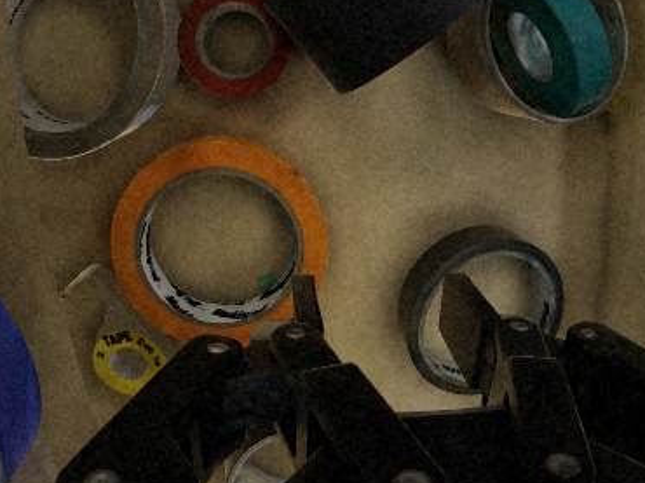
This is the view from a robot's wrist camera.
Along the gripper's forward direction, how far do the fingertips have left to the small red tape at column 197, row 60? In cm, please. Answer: 8.2 centimeters.
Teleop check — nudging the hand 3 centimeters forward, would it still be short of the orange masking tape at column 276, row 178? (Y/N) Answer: Y.
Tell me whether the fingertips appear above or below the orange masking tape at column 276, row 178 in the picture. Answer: Below.
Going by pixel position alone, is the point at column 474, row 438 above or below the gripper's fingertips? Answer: Below.
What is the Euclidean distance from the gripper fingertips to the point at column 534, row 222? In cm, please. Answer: 15.4 centimeters.
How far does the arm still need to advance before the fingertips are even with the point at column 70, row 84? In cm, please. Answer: 10.0 centimeters.
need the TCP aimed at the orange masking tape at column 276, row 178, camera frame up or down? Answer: Up.
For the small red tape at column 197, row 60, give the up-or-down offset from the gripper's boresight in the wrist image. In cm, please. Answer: 7.9 centimeters up.
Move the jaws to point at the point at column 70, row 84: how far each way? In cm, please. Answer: 14.1 centimeters to the left and 7.1 centimeters up.
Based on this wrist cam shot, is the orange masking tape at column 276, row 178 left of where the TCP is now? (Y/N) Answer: Y.
